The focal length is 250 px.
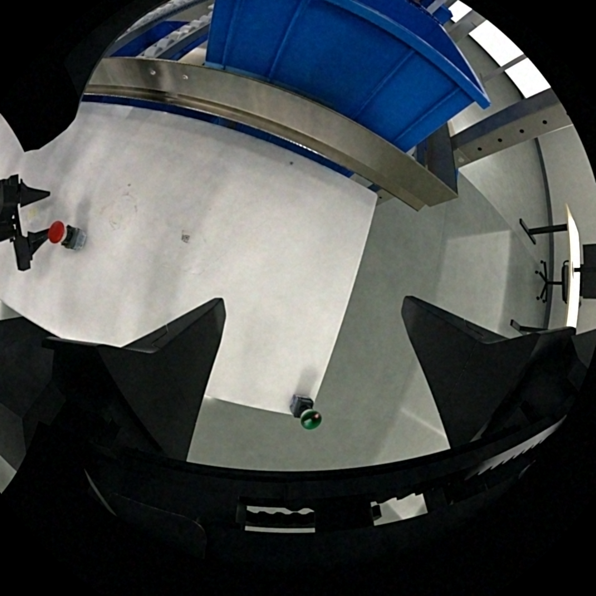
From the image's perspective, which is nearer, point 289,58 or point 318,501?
point 318,501

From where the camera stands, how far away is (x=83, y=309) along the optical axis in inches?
13.45

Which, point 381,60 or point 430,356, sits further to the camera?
point 381,60

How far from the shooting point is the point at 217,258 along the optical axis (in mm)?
416

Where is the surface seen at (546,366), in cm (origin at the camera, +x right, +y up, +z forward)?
(6.7, -1.8, 4.0)

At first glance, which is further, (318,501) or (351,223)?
(351,223)

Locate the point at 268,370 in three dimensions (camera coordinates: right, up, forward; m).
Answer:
(-0.056, -0.138, 0.450)

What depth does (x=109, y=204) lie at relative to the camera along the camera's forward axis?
34.8cm

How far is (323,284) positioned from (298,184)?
20.6cm

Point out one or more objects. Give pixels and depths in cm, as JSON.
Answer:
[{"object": "green button", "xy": [296, 406], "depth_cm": 43.1}, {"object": "red button", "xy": [58, 228], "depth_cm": 25.4}]

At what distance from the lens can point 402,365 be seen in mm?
1524

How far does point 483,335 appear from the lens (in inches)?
2.57

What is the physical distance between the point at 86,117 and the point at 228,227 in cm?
48.0

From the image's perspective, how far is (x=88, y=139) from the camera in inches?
12.35

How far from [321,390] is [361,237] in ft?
3.571

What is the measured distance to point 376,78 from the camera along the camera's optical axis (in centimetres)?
20.6

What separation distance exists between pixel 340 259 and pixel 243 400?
338 mm

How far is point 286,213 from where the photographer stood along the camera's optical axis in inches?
17.66
